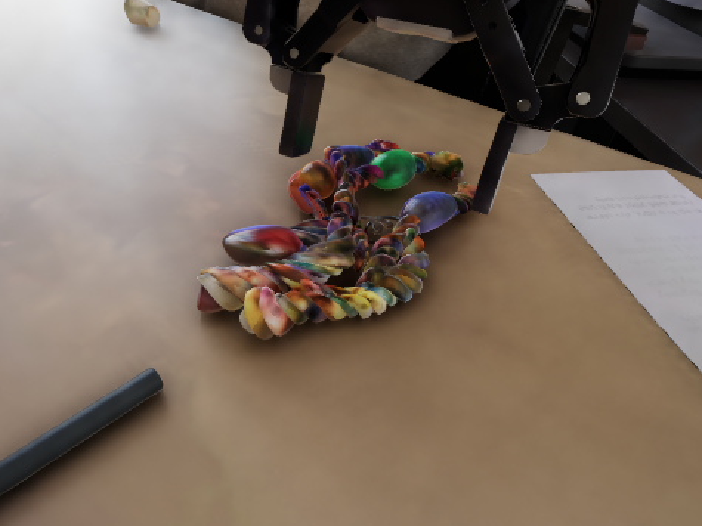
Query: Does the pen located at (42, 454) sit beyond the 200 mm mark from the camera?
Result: Nope.
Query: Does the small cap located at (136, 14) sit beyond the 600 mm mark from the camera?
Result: Nope.
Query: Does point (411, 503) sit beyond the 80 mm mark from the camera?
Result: Yep.
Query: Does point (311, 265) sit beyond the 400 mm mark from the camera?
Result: Nope.
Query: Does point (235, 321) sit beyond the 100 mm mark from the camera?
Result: Yep.
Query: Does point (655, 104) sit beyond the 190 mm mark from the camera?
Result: Yep.
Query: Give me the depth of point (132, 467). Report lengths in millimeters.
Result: 164 mm.
